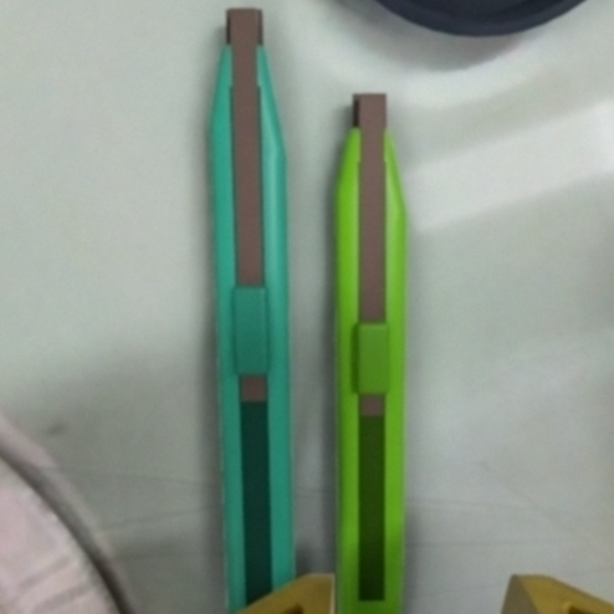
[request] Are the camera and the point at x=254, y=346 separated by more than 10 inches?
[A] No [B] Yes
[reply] A
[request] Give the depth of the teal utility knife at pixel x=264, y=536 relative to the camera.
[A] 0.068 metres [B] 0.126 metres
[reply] B
